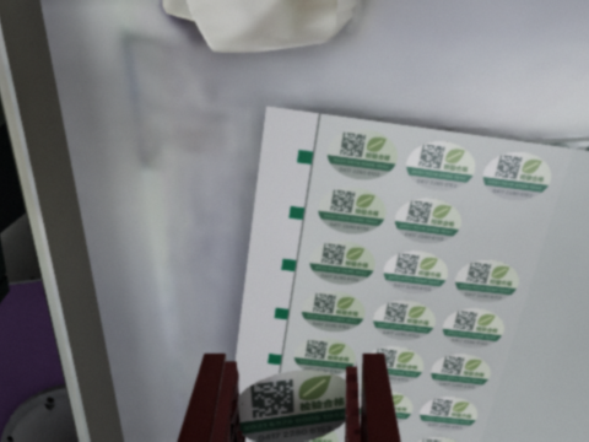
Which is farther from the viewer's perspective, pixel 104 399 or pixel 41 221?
pixel 104 399

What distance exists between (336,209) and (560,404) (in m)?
0.124

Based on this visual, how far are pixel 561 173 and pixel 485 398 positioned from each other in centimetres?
9.8

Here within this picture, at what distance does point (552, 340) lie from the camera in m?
0.286

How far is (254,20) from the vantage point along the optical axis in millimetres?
227

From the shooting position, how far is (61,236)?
259 millimetres

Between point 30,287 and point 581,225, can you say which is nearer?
point 581,225

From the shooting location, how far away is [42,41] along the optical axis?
0.807ft

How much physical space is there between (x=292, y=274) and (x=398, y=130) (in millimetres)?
65

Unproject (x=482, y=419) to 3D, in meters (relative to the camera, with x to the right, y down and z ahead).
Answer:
(0.075, 0.079, 0.304)

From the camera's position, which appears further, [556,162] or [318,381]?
[556,162]

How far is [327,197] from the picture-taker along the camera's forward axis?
0.854ft

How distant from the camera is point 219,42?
22.6 centimetres

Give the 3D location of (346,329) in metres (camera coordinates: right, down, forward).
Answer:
(0.019, 0.040, 0.285)

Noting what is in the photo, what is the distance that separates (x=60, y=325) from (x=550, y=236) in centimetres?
17.1

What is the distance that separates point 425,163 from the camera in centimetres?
25.4

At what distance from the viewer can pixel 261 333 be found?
0.939ft

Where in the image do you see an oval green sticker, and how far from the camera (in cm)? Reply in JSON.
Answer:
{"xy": [436, 173], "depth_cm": 25.5}
